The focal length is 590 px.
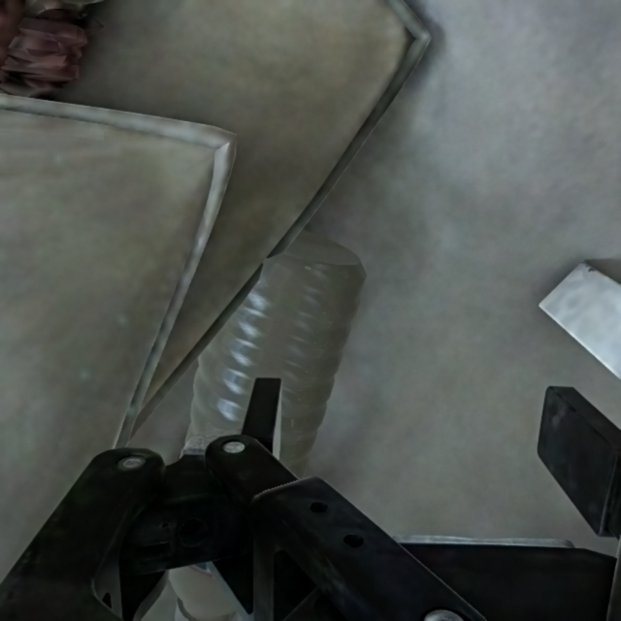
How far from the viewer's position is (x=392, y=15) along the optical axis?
8.18 inches

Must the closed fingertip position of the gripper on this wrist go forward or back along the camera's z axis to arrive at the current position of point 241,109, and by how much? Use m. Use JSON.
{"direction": "forward", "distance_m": 0.020}

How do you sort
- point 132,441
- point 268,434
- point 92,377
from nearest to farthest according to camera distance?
point 268,434
point 92,377
point 132,441

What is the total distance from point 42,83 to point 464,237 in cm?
19.1

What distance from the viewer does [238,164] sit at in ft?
0.640

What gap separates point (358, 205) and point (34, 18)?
0.160m

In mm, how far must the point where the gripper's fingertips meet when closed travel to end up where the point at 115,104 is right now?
123

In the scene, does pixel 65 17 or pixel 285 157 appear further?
pixel 285 157

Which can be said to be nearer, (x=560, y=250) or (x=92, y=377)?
(x=92, y=377)

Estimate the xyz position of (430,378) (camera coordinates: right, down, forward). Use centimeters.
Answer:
(6.3, 3.6, 31.0)

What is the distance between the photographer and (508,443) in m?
0.324

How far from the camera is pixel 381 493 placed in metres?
0.323

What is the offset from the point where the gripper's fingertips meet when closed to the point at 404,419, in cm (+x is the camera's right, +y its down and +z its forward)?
(2.2, 3.2, 14.4)

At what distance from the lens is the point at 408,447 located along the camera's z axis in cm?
31.7

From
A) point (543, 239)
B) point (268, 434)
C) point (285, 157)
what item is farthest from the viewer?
point (543, 239)

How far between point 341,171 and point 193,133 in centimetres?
8.1

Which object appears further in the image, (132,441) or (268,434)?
(132,441)

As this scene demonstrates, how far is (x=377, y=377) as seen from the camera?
12.09 inches

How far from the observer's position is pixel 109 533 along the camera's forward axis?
0.089m

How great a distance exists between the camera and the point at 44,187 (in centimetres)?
13.0

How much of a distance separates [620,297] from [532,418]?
106 mm

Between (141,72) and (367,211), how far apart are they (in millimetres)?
132

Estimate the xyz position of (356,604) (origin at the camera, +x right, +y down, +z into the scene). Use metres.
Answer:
(0.006, 0.036, 0.073)

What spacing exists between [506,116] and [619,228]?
0.078 meters

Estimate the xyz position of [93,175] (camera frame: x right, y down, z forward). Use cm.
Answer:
(-5.0, -3.1, 13.6)

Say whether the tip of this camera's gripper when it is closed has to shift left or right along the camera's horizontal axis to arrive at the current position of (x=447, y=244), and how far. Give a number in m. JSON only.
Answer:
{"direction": "right", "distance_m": 0.039}

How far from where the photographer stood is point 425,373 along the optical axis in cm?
30.9
